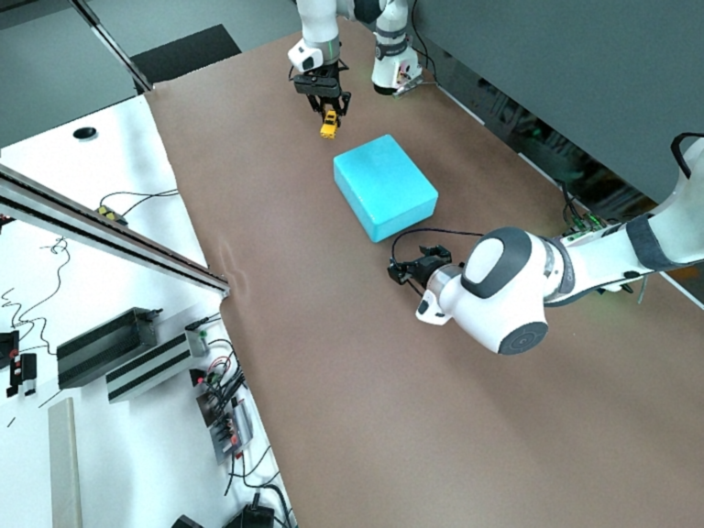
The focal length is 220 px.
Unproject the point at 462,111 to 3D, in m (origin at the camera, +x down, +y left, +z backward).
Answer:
(-0.650, -0.470, -0.942)

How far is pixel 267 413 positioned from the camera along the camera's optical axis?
0.586 meters

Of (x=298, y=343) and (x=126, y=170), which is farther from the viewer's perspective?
(x=126, y=170)

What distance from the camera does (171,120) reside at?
1.033 meters

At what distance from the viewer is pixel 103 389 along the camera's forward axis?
2.113ft

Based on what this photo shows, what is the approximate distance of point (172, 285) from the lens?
29.43 inches

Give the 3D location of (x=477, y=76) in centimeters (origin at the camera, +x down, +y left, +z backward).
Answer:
(-112.9, -75.3, -133.2)

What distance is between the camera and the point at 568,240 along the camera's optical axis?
26.06 inches

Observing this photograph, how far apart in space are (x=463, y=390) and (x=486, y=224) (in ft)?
1.711

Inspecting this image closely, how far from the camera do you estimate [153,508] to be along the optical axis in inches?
21.26

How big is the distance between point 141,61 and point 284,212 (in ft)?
5.060

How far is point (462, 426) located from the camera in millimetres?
551

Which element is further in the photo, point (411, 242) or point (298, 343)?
point (411, 242)

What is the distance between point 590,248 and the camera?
1.040 feet

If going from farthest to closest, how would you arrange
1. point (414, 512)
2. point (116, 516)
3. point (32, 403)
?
point (32, 403) > point (116, 516) > point (414, 512)

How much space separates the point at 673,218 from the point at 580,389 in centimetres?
54.1

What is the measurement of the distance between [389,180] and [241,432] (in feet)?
2.668
